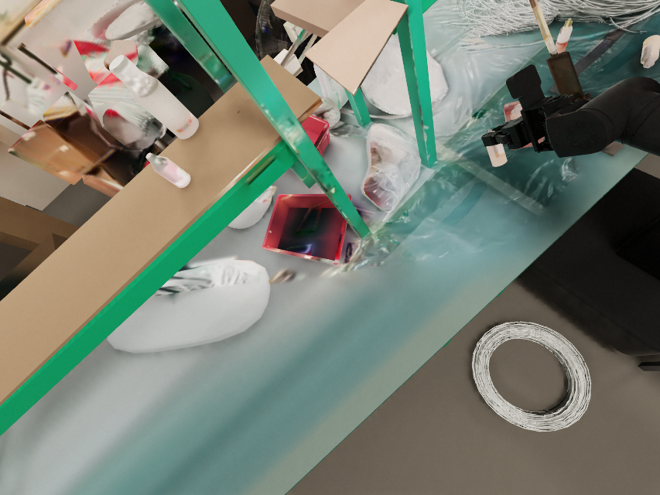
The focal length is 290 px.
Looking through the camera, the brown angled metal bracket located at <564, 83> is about 88 centimeters away.
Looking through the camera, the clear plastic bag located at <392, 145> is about 100 centimeters away.
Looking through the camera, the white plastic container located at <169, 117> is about 68 centimeters away.
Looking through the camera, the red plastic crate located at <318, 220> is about 112 centimeters away.
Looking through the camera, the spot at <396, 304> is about 90 centimeters away.
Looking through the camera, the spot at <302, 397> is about 90 centimeters away.
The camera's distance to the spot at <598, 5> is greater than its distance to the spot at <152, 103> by 34 centimeters.
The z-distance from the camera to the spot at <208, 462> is 93 centimeters.
